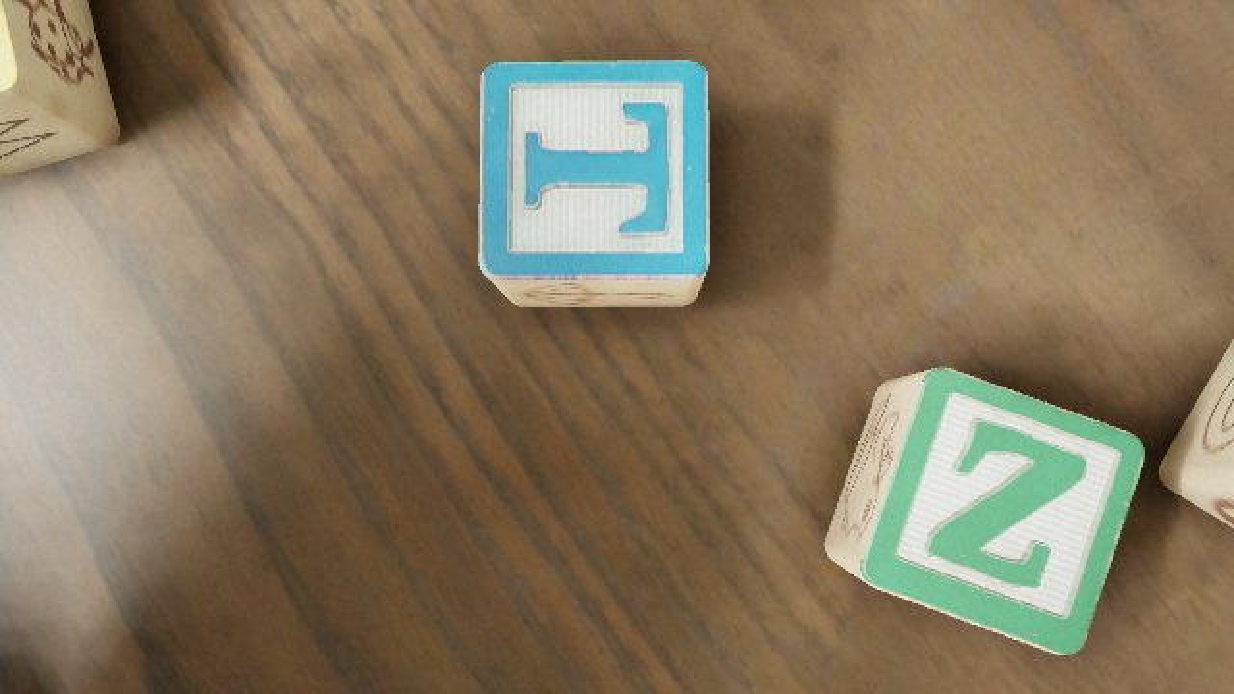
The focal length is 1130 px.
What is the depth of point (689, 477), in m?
0.176
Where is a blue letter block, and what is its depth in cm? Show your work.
Location: (562, 182)
Edges: (480, 183), (707, 183)
Apparent size = 707 − 480 = 227 px
Real size ≈ 3.0 cm
Depth = focal length × real size / apparent size = 1130 × 3.0 / 227 = 14.9 cm
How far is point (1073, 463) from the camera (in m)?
0.145
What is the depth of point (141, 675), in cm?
17.6
